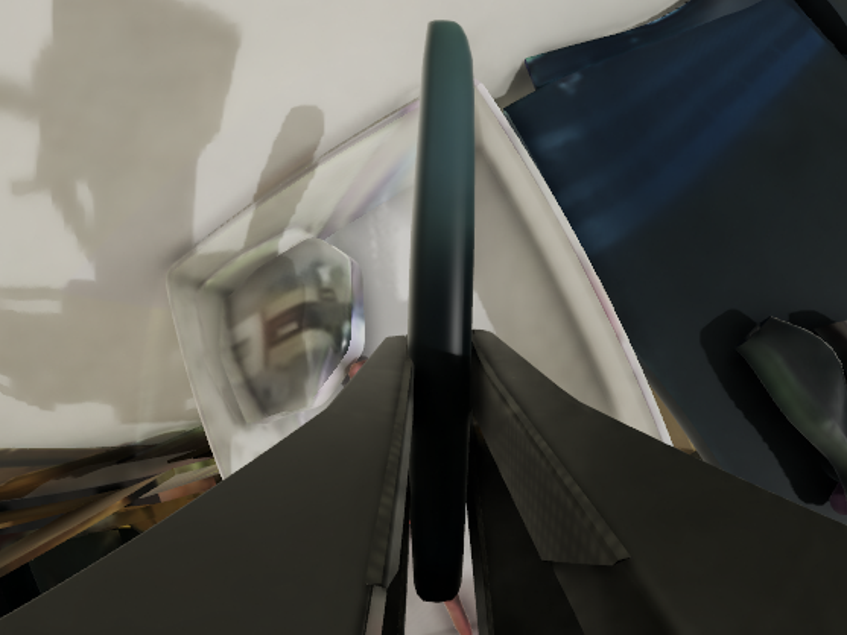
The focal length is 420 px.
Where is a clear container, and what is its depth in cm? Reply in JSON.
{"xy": [289, 350], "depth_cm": 17.4}
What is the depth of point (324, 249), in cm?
19.0
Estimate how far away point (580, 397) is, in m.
0.159
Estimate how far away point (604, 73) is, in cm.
15.4
